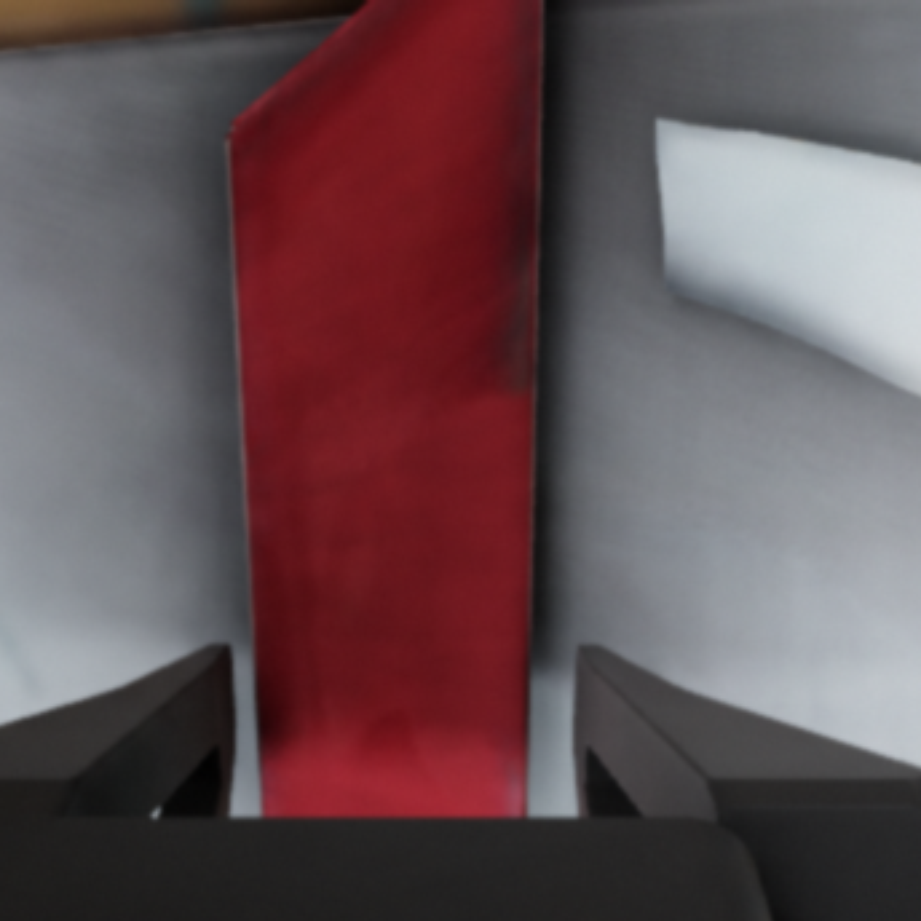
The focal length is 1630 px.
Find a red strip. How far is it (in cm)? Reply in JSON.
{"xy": [386, 593], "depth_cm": 19.1}
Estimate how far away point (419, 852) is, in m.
0.12
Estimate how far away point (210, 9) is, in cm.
18.1
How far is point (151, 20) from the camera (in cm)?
18.2
